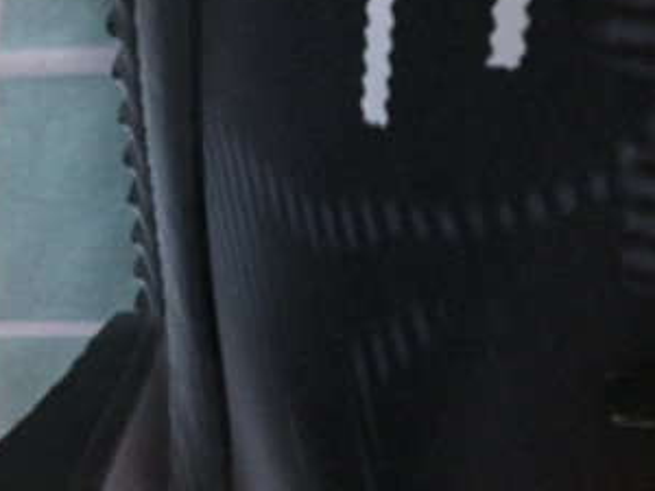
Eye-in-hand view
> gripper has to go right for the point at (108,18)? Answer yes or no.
no
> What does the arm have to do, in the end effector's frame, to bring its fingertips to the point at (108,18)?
left by 5.9 cm, up by 3.4 cm, forward by 2.4 cm
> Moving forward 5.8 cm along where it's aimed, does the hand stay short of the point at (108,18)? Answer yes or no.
no
